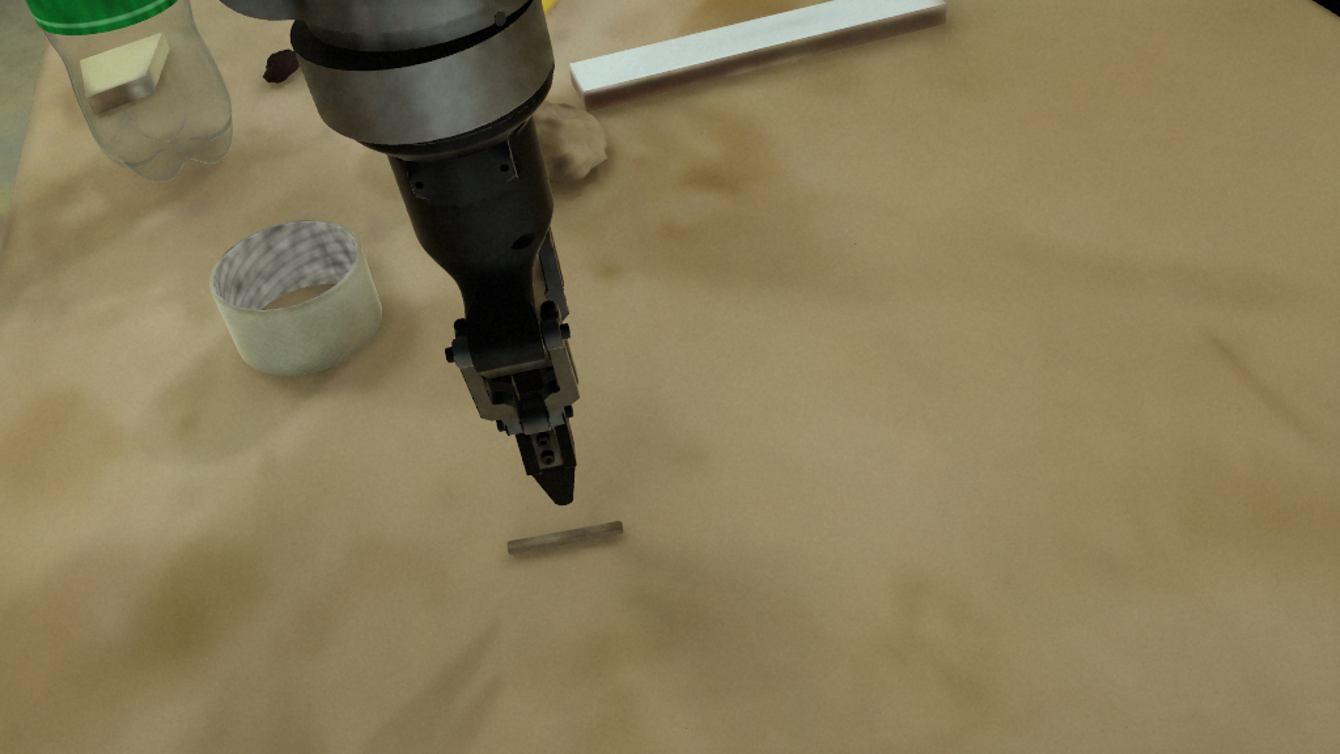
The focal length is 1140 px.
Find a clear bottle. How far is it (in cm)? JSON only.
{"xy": [178, 101], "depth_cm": 72.9}
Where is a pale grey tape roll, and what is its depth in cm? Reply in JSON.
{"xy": [268, 266], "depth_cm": 65.2}
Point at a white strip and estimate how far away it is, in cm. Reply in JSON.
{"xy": [716, 55], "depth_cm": 79.9}
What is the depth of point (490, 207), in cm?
36.6
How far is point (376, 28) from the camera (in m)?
0.308
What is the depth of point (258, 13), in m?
0.320
